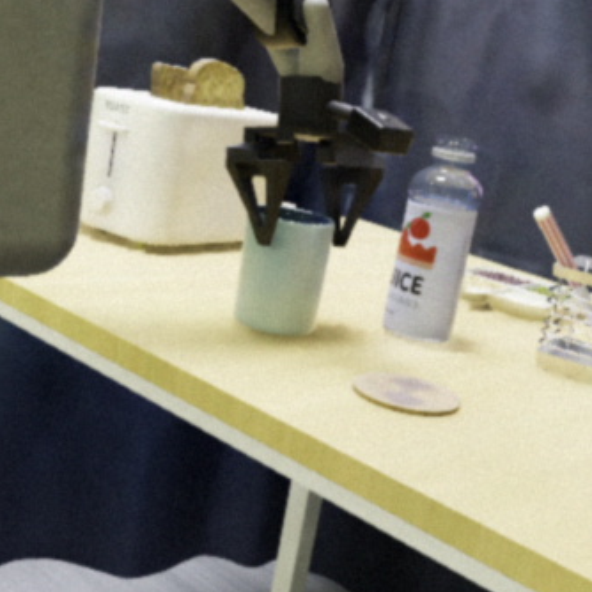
* **farthest of the round coaster seen at [412, 401] and the wire container seen at [562, 360]:** The wire container.
* **the surface at [124, 318] distance from viewpoint:** 897 millimetres.
* **depth of the pale green cup seen at [282, 305]:** 923 millimetres.
* **depth reading for the juice bottle seen at [440, 270]:** 971 millimetres.
* **the surface at [2, 557] farther than the surface at [105, 27] by:** 278 millimetres.
* **3D distance between the wire container seen at [562, 360] and the juice bottle seen at [440, 270]:** 145 millimetres.
* **further back: the surface at [181, 217] or the surface at [256, 156]:** The surface at [181, 217].
* **lens-to-surface at [204, 289] distance:** 1047 millimetres.
